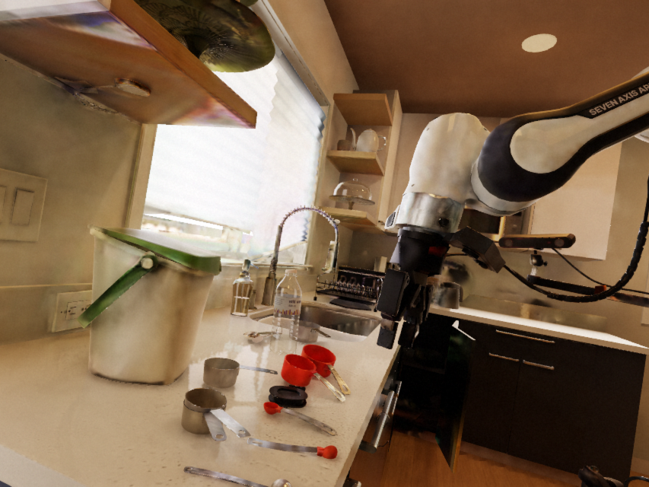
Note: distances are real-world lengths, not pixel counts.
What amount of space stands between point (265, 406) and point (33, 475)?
28.1cm

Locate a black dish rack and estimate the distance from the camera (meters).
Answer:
[361,282], 2.263 meters

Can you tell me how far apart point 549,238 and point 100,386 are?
3.397 ft

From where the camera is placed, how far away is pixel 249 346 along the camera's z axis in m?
0.899

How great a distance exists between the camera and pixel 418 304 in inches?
22.67

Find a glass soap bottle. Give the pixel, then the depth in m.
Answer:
[240, 285], 1.218 m

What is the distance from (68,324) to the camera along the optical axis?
75.0cm

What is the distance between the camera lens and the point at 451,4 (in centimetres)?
187.0

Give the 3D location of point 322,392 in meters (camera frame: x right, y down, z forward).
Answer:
(-0.005, 0.271, 0.685)

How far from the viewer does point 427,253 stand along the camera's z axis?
525 millimetres

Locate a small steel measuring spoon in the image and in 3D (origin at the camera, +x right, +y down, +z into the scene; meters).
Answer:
[204,472], at (-0.127, 0.241, 0.388)

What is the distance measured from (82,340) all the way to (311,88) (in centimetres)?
171.3

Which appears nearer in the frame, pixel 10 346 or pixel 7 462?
pixel 7 462

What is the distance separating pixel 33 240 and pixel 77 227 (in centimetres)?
9.8

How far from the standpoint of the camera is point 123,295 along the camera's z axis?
0.556 meters

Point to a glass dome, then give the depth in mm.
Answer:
(360, 188), 2338 mm

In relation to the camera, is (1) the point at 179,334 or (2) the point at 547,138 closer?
(2) the point at 547,138

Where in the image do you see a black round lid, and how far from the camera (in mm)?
[294, 395], 617 mm

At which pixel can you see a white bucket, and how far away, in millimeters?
(137, 286), 555 millimeters

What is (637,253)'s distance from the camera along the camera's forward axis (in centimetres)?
60.1

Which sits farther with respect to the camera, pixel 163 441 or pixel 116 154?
pixel 116 154

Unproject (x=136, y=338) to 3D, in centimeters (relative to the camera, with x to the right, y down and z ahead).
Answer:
(-29.1, 14.7, 56.3)

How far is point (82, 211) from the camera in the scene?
2.525ft
